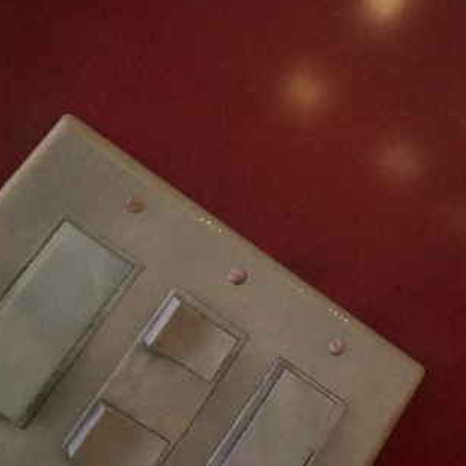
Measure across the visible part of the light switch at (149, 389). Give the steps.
Actual size ≈ 3.2 cm
Opposite edges: (117, 368), (194, 419)
Size in the image = √((194 - 117)² + (419 - 368)²) = 92 px
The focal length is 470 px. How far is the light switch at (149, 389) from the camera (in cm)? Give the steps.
Distance from the camera = focal length × actual size / size in the image = 470 × 3.2 / 92 = 16.3 cm
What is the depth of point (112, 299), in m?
0.16
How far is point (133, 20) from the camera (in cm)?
18.2
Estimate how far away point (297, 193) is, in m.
0.19
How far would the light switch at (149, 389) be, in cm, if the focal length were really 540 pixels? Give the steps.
Distance from the camera = focal length × actual size / size in the image = 540 × 3.2 / 92 = 18.8 cm
